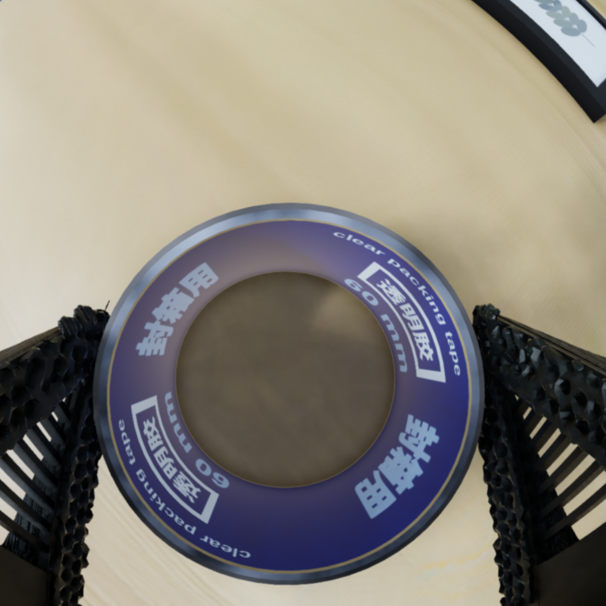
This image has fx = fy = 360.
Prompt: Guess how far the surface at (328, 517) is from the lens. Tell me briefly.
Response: Estimated at 8.8 cm.

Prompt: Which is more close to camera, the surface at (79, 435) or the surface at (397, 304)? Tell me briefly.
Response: It's the surface at (79, 435).

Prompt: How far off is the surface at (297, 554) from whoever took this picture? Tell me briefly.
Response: The camera is 7.0 cm from the surface at (297, 554).

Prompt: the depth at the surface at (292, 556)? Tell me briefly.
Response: 6.9 cm.

